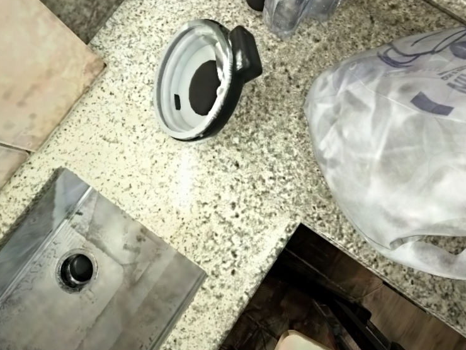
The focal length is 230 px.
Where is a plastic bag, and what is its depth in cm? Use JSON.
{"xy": [462, 173], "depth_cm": 24.9}
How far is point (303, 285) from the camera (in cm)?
117.7
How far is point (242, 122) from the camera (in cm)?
49.7
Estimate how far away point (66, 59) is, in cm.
43.2
